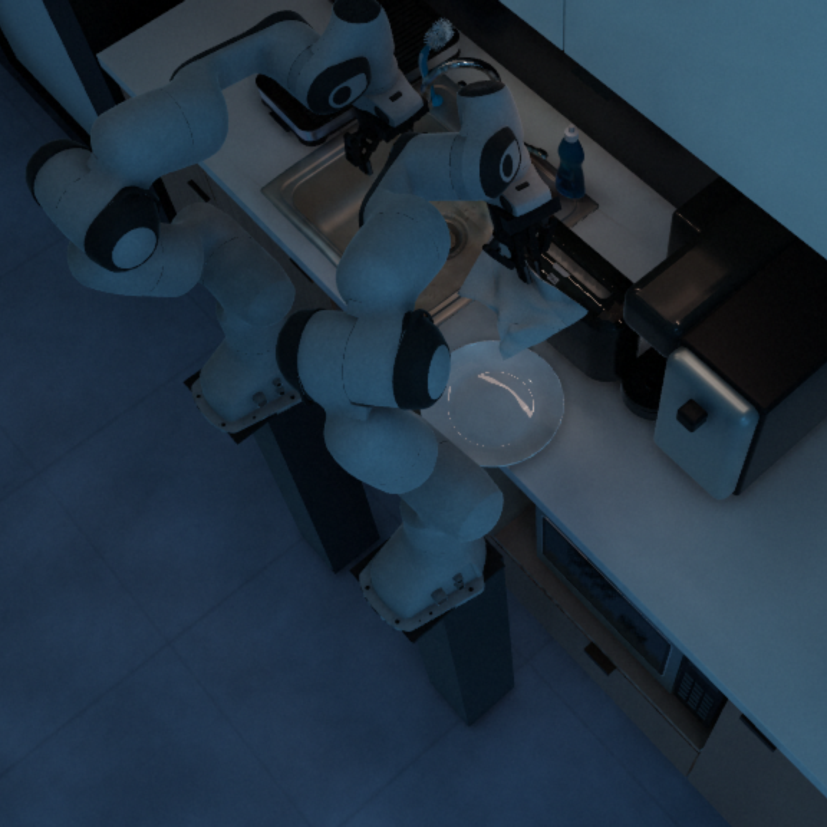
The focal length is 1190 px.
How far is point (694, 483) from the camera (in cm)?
206.4
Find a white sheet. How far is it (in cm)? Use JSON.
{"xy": [537, 320], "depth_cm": 193.7}
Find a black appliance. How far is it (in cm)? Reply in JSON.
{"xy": [679, 306], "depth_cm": 186.7}
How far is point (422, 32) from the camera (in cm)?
254.9
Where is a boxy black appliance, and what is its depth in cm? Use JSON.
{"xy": [750, 363], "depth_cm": 181.4}
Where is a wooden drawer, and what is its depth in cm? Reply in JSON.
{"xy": [684, 753], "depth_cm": 243.9}
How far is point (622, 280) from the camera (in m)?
2.044
